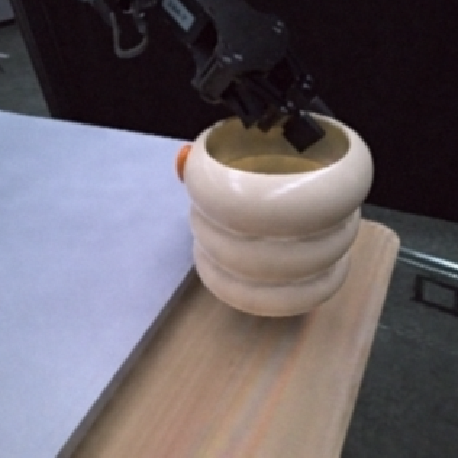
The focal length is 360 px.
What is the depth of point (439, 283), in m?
1.02
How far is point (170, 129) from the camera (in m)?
1.44
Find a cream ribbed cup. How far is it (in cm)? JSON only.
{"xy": [292, 250], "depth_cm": 18.1}
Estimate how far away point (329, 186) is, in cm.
16.3
